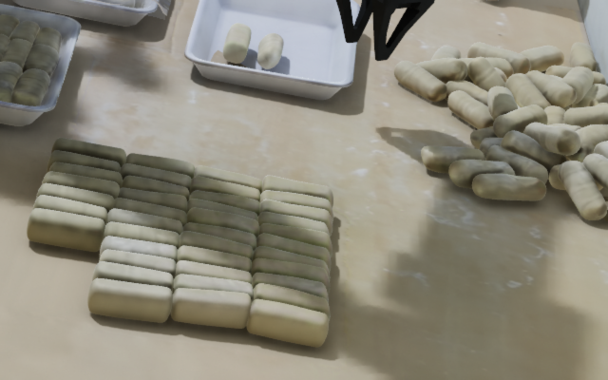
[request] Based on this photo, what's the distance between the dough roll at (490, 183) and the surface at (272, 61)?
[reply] 0.30 m
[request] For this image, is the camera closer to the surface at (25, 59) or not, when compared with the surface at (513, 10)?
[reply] Yes
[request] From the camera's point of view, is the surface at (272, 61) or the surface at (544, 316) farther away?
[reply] The surface at (272, 61)
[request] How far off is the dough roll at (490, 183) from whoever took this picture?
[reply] 1.89 m
